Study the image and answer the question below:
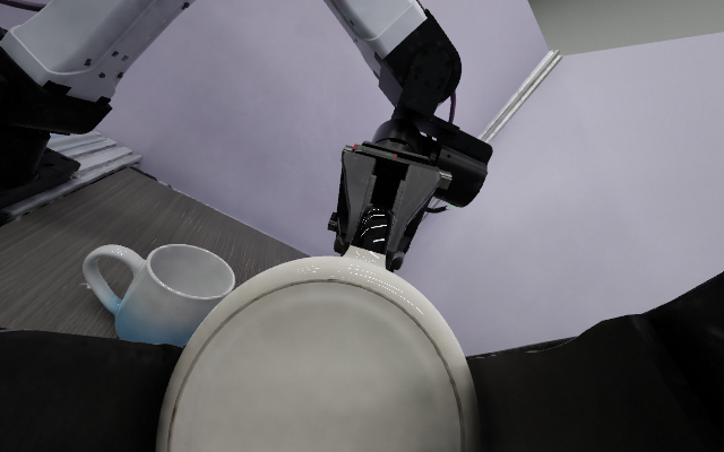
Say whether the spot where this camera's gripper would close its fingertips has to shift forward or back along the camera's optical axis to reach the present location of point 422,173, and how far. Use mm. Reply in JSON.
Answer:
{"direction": "forward", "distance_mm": 69}

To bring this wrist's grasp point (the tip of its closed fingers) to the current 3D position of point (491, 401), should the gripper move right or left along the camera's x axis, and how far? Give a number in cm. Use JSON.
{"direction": "right", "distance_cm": 4.3}

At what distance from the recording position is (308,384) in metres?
0.064

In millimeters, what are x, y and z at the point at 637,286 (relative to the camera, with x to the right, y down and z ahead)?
(460, 101, 412)

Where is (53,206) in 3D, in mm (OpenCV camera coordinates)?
(-408, -26, 327)

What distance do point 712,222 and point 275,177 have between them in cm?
85.4

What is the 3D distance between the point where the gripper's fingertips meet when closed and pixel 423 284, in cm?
69.6

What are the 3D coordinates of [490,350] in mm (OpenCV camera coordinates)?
(275, 267, 528)

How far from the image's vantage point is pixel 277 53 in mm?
571

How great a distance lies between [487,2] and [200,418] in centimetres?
95.8

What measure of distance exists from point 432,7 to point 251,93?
504mm

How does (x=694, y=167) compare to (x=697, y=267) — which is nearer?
(x=697, y=267)

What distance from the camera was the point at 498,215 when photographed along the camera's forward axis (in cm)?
66.6

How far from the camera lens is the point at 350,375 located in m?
0.064

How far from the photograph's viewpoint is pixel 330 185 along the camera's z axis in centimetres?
74.8

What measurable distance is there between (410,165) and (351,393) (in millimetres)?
132

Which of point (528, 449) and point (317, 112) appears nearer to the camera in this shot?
point (528, 449)

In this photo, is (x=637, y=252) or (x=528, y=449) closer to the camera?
(x=528, y=449)

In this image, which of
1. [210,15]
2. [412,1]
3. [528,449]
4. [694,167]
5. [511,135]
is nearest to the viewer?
[528,449]

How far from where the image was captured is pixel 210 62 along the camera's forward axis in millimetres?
542

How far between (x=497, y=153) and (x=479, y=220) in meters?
0.241

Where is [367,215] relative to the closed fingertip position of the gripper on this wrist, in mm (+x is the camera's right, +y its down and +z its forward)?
(13, -49, 16)

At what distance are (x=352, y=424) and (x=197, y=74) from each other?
713mm

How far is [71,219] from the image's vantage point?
1.075ft

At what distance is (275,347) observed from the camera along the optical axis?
65 mm

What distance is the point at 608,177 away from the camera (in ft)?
1.698

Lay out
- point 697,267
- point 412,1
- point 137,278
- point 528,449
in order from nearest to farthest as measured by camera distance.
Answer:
point 528,449, point 412,1, point 137,278, point 697,267
